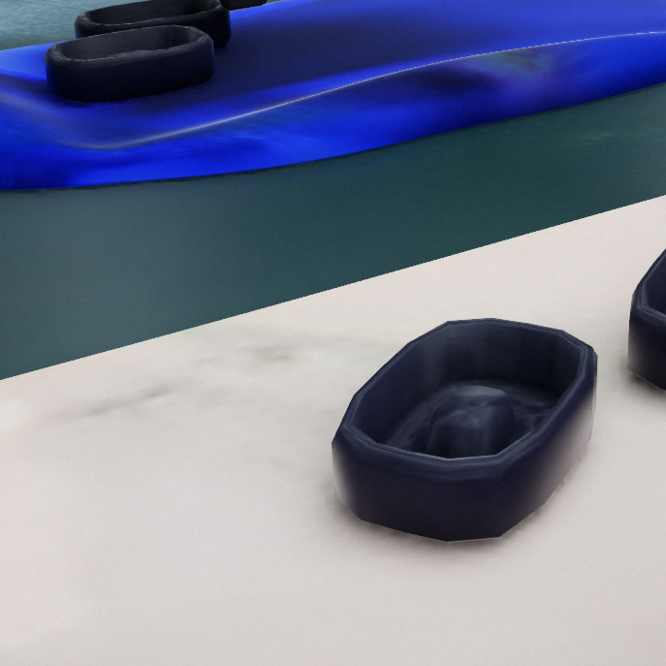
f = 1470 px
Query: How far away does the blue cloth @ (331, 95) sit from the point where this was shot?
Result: 41.3 centimeters or so.
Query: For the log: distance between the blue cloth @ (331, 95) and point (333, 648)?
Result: Around 25.0 centimeters, point to point.
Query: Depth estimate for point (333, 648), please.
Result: The camera is 18.7 centimeters from point (333, 648).
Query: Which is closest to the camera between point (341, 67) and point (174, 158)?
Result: Point (174, 158), I think.
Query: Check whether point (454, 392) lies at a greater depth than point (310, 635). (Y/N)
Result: Y
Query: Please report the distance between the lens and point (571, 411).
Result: About 21.6 centimeters from the camera.
